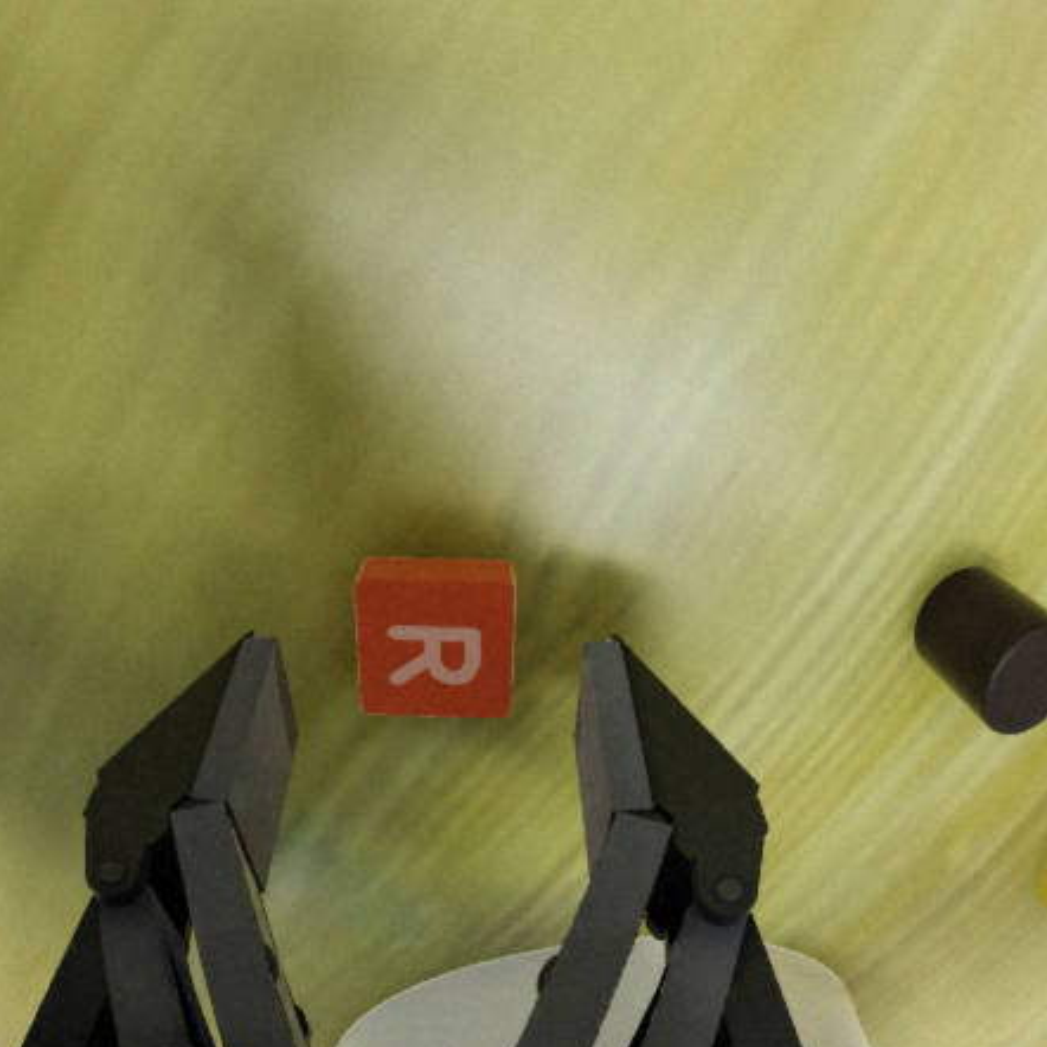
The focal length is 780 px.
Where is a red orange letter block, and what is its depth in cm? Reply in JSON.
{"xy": [422, 669], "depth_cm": 14.8}
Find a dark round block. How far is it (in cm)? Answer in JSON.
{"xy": [1012, 652], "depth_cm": 12.7}
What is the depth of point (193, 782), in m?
0.101
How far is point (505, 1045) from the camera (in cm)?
15.4
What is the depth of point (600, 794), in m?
0.108
